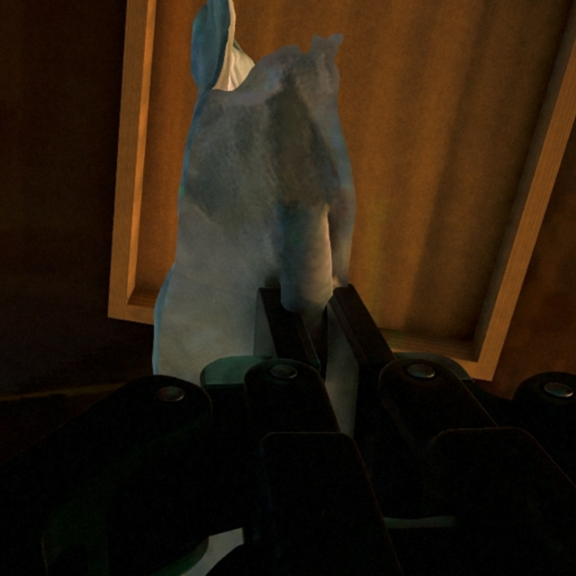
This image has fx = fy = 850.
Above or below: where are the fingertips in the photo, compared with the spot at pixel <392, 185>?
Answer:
below
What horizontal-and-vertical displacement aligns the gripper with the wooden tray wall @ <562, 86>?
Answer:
118 millimeters right, 24 millimeters up
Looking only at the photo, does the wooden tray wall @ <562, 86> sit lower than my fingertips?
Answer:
no
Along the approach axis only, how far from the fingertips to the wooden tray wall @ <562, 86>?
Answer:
151 millimeters
